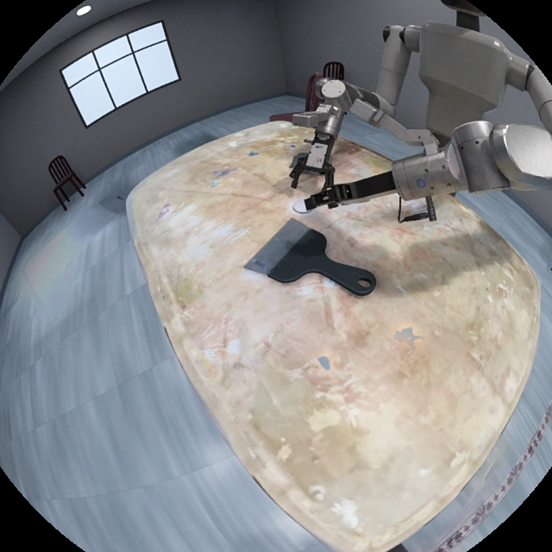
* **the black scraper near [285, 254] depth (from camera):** 451 mm.
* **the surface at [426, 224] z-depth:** 459 mm.
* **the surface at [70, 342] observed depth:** 1222 mm.
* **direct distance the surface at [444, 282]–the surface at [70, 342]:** 2150 mm.
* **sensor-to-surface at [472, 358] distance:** 282 mm.
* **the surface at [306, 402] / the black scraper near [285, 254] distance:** 272 mm.
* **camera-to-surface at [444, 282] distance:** 372 mm.
